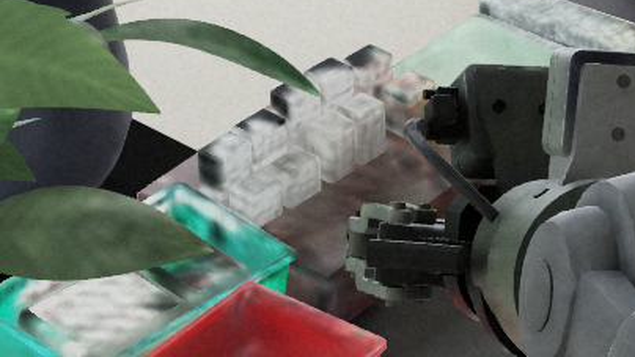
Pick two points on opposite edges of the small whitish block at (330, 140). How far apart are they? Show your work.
Real size ~ 3.9 cm
Opposite edges: (330, 110), (330, 183)
Apparent size = 183 - 110 = 73 px
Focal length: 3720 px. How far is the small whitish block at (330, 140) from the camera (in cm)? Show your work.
Depth = focal length * real size / apparent size = 3720 * 3.9 / 73 = 198.7 cm
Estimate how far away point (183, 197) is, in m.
1.976
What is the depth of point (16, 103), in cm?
149.2
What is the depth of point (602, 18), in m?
2.185
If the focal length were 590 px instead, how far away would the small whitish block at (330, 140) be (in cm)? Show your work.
Depth = focal length * real size / apparent size = 590 * 3.9 / 73 = 31.5 cm
